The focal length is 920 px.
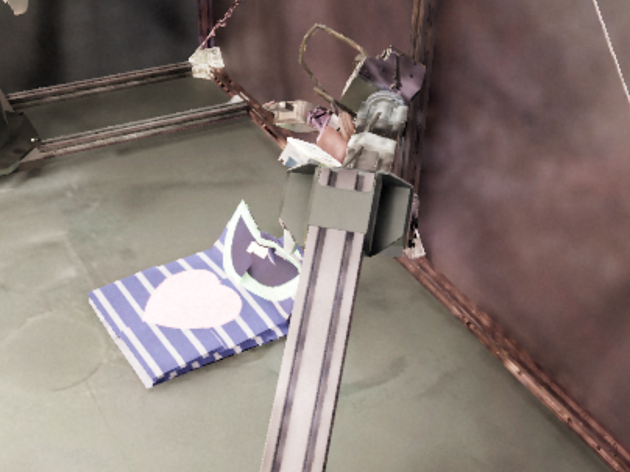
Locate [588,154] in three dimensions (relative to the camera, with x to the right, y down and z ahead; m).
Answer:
(0.252, -0.075, 0.835)

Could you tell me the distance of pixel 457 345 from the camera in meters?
1.028

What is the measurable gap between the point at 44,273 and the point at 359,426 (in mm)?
438

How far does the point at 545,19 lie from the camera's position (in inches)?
33.03

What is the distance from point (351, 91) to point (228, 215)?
39.0 cm

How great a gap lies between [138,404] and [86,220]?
13.65 inches

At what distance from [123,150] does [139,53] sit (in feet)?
0.804

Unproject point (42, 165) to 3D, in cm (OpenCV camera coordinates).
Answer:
(-37.7, -9.7, 128.5)

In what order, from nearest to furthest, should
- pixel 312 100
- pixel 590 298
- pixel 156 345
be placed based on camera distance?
pixel 590 298
pixel 156 345
pixel 312 100

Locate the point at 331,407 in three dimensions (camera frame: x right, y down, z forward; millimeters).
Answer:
(11, 113, 606)

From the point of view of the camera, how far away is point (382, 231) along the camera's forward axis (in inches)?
26.25

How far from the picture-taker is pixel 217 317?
1018 millimetres

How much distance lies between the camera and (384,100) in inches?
34.32

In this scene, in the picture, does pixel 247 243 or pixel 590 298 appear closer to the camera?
pixel 590 298

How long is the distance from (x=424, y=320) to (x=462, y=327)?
0.144 ft

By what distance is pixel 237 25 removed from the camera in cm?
146.3

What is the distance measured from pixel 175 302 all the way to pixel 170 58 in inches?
25.56

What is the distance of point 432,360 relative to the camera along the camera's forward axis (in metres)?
1.006

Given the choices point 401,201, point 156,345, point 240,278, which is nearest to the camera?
point 401,201

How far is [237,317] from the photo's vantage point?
1021 mm

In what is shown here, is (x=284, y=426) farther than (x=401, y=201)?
No

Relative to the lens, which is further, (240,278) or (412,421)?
(240,278)

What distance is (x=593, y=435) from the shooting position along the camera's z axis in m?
0.897
